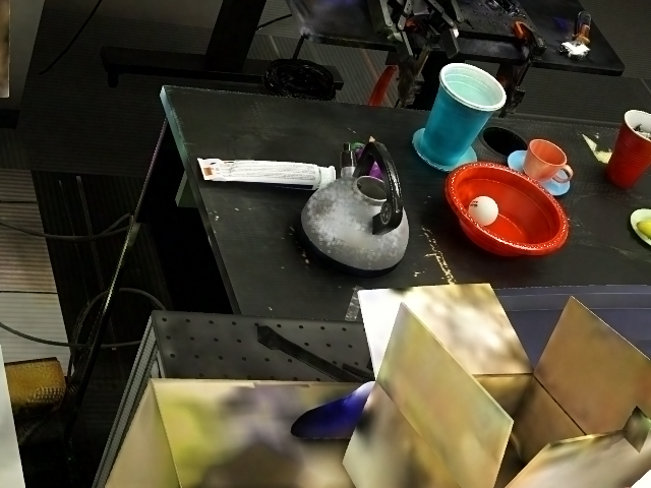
Is the kettle located at (332, 226) more than 0.8 m from where the picture was taken?

yes

Estimate the true distance between pixel (400, 130) and the red bowl located at (516, 230). I need it in metres. Answer in a sentence.

Pixel (400, 130) and the red bowl located at (516, 230) sit about 0.23 m from each other.

What's the depth to the blue cup located at (472, 88)? I need it in metres. Answer in a sentence.

The camera is separated from the blue cup located at (472, 88) by 1.95 m.

What's the camera depth reading for the red bowl located at (516, 230)? I need it in metres. Answer in a sentence.

The camera depth at the red bowl located at (516, 230) is 1.89 m.

Distance of the white toothpaste tube located at (254, 173) from the lens? I need it in metres. Answer in a sentence.

The distance between the camera and the white toothpaste tube located at (254, 173) comes out to 1.76 m.

I need to know: is pixel (400, 130) nearer the camera than pixel (591, 352) is?

no

